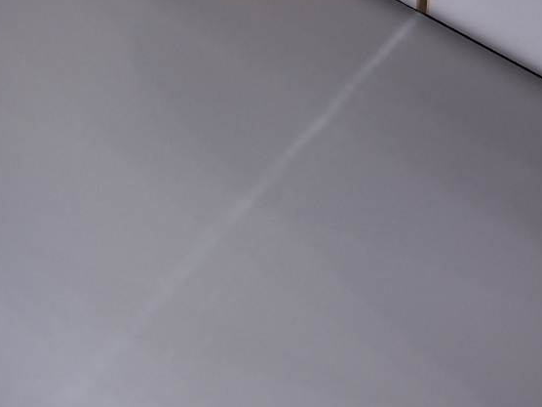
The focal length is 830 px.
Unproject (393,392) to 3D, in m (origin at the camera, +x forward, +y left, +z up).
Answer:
(0.312, -0.045, -0.069)

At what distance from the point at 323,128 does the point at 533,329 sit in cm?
11.1

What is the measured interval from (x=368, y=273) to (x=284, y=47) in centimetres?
10.4

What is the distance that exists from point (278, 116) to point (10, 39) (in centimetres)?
13.4

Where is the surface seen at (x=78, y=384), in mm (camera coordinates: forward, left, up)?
(328, 77, -72)

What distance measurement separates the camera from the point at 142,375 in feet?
1.069

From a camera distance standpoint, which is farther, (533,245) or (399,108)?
(399,108)

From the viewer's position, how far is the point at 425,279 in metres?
0.322

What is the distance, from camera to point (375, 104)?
0.344 m

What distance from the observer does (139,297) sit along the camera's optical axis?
0.335 metres

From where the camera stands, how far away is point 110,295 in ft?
1.106

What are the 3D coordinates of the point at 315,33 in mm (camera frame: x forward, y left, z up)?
(357, -19, 72)

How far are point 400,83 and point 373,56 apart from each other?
17 millimetres

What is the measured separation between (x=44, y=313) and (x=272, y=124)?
0.405ft

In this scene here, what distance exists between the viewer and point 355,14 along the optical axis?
1.172ft

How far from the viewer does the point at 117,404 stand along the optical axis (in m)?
0.324

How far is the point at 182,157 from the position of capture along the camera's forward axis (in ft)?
1.147

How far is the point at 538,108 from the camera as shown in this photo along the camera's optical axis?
13.18 inches

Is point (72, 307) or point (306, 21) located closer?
point (72, 307)

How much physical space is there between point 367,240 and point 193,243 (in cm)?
7.0

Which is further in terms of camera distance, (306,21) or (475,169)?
(306,21)
